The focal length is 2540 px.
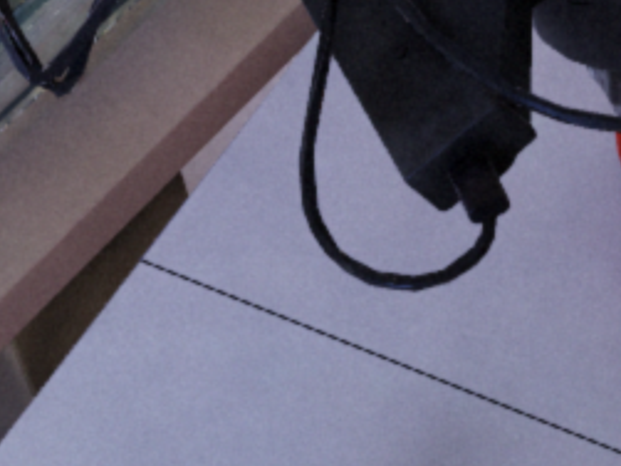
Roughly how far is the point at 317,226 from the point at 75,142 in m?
0.407

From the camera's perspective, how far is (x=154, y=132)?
3.536 ft

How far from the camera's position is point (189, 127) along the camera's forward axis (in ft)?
3.568

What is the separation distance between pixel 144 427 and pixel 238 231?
0.101 metres

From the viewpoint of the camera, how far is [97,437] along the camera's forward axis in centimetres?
99.2

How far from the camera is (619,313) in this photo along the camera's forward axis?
993mm

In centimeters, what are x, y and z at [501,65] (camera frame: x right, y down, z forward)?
(5.1, -4.5, 68.6)

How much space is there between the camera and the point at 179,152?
1090 mm

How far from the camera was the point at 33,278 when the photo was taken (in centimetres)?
104.6

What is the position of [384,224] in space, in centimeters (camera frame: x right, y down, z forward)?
(3.0, -0.4, 103.9)

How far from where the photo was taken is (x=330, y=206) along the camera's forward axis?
1049 mm

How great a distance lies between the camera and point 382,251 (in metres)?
1.030

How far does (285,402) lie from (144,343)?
0.220ft

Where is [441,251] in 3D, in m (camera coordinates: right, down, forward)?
(0.053, 0.007, 1.026)

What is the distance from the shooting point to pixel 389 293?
1.016 m
